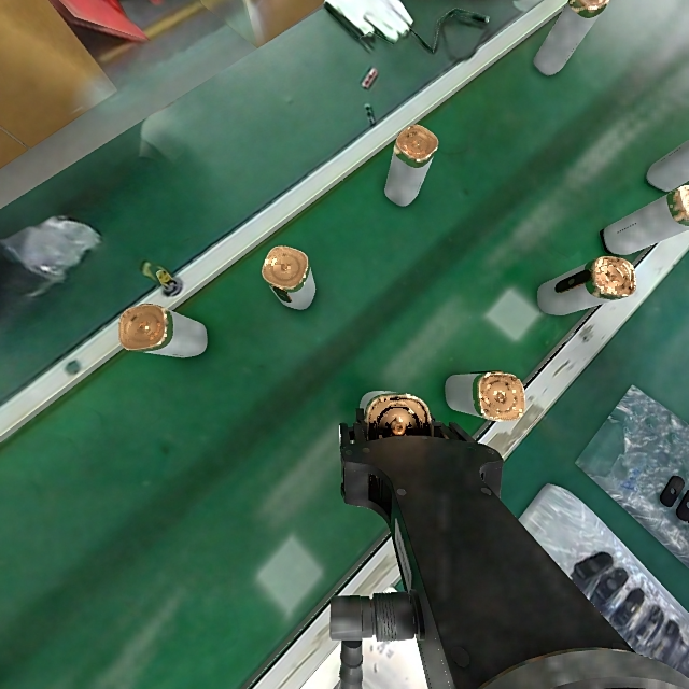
The direct distance between the dark cable near column 466, row 14 and the clear plastic sheet near column 648, row 457 works out to 78.5 centimeters.
The clear plastic sheet near column 648, row 457 lies at roughly 27.5 centimeters from the camera.
The real-world distance between pixel column 1, row 461 and the white canister near column 187, row 339 is approximately 28.7 centimeters.
